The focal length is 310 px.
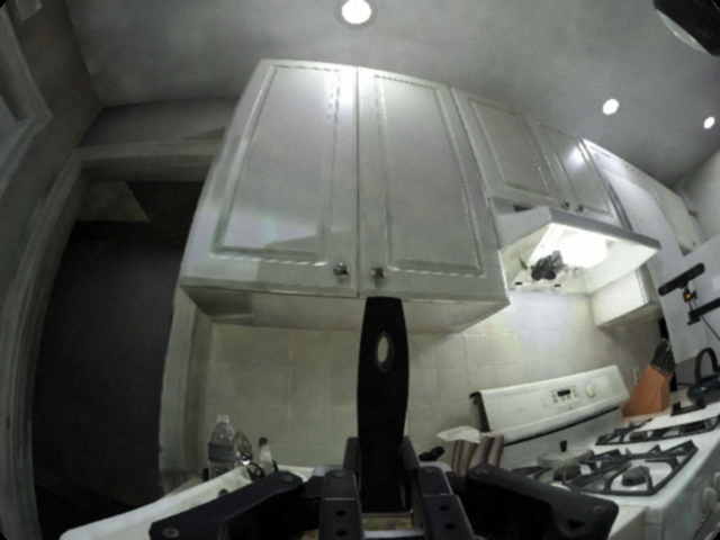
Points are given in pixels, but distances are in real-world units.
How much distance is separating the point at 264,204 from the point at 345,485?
2.143 ft

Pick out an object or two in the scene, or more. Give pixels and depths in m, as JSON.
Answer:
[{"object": "cabinet door", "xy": [493, 127], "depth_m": 0.985}, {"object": "wooden knife block", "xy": [648, 387], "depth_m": 0.804}, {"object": "burner grate", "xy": [577, 480], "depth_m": 0.425}]

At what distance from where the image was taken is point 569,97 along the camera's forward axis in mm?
1153

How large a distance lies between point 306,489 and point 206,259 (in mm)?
588

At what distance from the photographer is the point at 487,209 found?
790mm

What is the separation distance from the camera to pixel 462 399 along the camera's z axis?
864mm

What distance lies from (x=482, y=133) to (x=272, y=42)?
92.6 centimetres

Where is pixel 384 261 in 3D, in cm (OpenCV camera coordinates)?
(5.2, -1.8, 65.9)

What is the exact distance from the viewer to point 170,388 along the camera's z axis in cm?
70.8

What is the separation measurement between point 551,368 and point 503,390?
0.342 metres

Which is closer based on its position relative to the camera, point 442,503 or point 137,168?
point 442,503

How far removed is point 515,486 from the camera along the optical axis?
0.074 m

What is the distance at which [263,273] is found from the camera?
1.958ft

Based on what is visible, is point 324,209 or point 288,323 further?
point 288,323

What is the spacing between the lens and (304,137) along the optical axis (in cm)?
77.1

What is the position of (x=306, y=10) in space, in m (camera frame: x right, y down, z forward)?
(-0.208, -1.008, 0.880)

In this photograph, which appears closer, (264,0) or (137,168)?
(264,0)

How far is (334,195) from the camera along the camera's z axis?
707 mm
